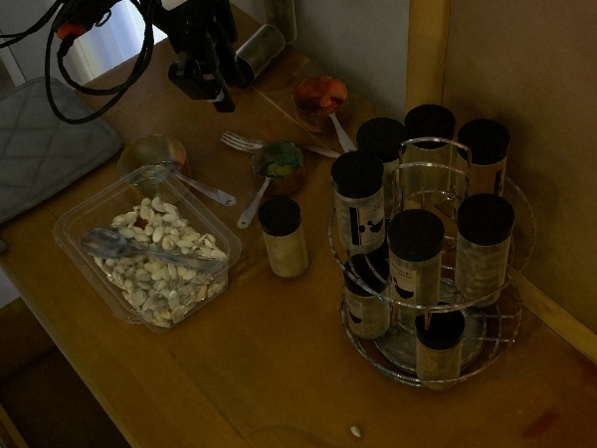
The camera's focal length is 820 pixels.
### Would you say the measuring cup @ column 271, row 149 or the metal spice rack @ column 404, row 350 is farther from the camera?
The measuring cup.

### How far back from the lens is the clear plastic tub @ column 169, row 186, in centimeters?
93.3 cm.

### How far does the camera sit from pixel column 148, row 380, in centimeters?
84.9 cm.

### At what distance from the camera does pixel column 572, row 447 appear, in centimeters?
75.1 cm.

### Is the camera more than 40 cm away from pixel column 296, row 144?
Yes.

